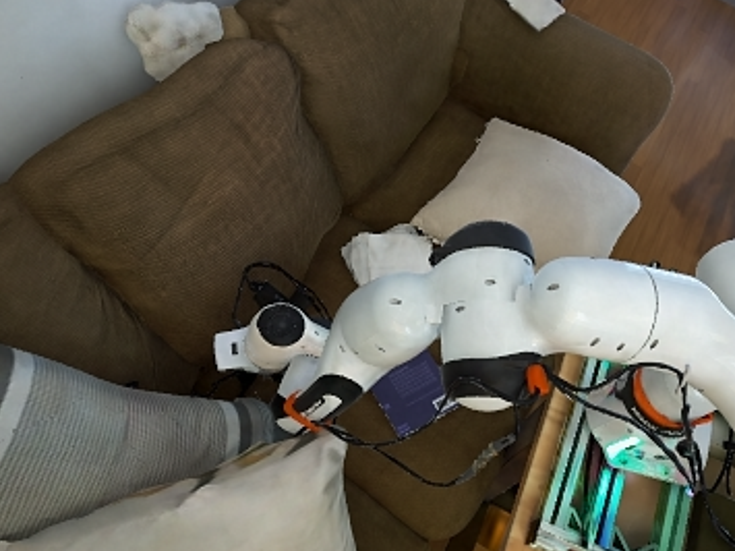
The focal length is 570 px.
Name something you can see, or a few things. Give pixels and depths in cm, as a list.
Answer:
- white notebook [537, 15]: 149.1 cm

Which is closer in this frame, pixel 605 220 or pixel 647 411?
pixel 647 411

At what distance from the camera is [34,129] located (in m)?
1.102

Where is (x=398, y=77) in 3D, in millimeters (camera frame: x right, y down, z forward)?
(89, -452, 1373)

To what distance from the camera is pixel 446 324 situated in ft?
2.046

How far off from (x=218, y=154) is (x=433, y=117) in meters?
0.775

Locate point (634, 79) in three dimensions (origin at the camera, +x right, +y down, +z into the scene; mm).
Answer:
(707, -506, 1453)

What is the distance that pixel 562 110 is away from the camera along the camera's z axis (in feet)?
5.104

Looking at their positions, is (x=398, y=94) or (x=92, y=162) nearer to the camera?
(x=92, y=162)

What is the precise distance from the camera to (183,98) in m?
1.069

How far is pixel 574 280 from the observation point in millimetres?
539

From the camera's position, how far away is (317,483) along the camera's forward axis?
2.714 feet

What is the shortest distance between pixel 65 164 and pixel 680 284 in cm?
89.7

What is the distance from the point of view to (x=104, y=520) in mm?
787

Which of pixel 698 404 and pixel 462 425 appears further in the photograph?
pixel 462 425

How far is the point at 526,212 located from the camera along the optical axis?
1.314 meters

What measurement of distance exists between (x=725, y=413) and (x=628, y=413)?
23.1 centimetres

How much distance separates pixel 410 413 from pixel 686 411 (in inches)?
27.65
